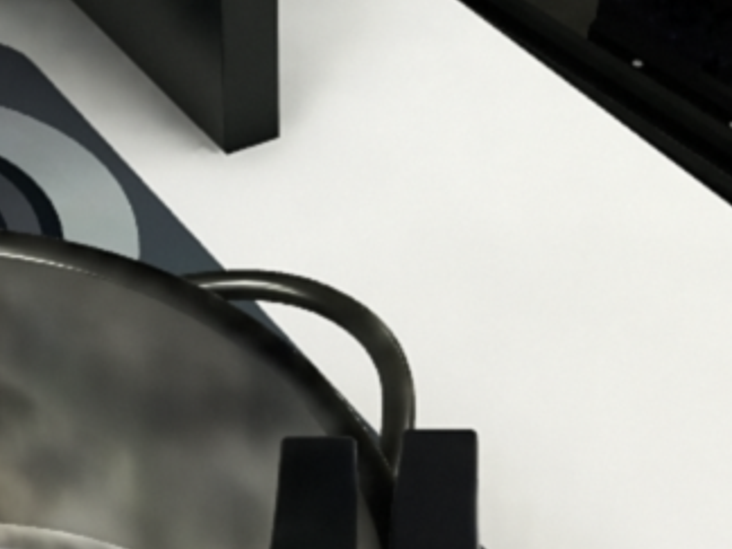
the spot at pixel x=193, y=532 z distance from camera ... 23cm
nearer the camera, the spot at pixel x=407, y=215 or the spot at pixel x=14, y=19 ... The spot at pixel x=407, y=215
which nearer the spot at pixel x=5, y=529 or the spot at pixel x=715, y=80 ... The spot at pixel x=5, y=529
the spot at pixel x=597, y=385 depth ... 32cm
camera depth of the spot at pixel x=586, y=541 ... 29cm
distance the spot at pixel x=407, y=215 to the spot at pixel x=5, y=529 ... 13cm
